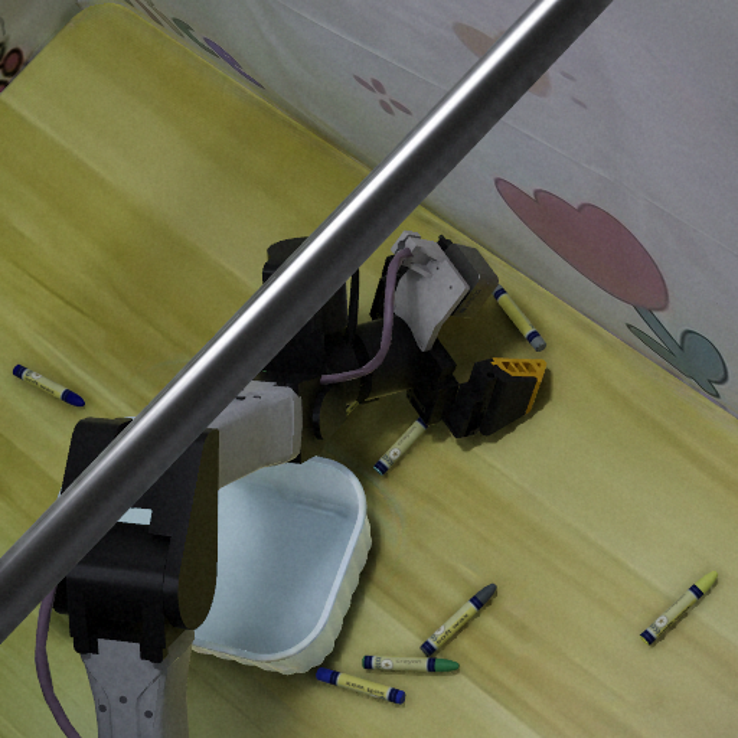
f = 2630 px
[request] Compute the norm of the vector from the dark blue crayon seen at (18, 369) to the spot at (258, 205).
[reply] Straight line: 0.8 feet.
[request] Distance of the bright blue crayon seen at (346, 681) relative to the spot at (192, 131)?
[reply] Approximately 1.7 feet.
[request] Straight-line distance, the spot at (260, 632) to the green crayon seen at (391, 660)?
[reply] Somewhere around 0.4 feet.
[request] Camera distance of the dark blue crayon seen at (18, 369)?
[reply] Approximately 7.0 feet.
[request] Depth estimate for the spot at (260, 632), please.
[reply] Roughly 6.4 feet.
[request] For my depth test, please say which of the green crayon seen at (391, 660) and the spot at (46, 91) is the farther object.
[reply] The spot at (46, 91) is deeper.
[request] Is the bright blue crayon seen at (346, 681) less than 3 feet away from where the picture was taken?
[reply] No
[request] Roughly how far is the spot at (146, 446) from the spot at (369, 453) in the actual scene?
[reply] Best guess: 3.9 feet.
